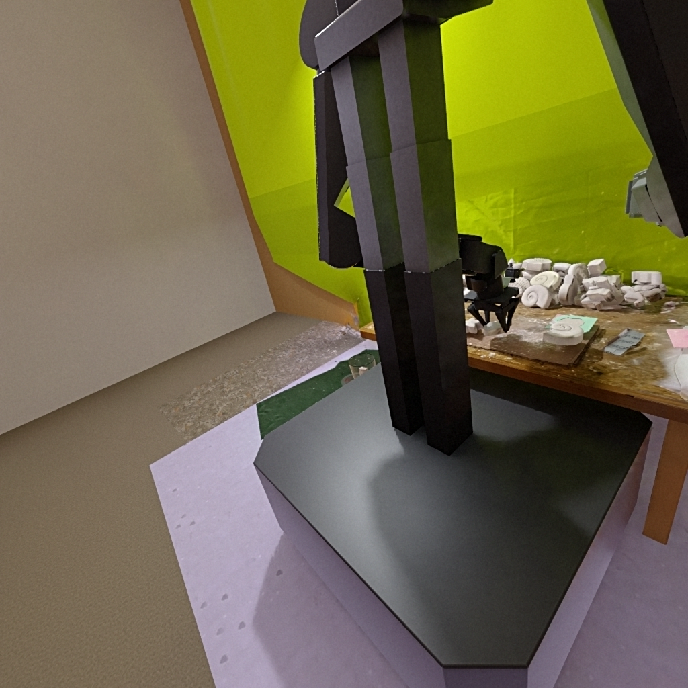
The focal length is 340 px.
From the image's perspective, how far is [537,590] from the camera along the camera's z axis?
411mm

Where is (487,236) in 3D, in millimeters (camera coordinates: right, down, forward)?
(484, -364, 1141)

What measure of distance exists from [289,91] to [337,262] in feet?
4.170

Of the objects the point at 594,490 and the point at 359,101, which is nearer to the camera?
the point at 359,101

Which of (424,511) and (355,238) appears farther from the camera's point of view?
(355,238)

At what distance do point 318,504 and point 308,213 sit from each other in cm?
150.7

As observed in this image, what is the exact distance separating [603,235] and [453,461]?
2.501 feet

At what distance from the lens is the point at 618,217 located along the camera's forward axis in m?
0.859

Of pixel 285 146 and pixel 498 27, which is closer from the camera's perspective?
pixel 498 27

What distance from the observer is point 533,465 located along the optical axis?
57.4cm

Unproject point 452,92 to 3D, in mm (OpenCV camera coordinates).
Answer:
(322, -747, 1003)

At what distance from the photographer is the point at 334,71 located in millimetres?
474

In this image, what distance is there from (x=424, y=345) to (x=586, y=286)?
0.629 meters

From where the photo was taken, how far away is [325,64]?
46.8 centimetres

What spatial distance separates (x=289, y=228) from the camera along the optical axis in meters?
1.966

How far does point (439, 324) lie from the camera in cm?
52.9

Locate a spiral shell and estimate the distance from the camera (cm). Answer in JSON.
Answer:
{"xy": [531, 295], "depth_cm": 94.6}

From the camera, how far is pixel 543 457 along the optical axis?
585mm
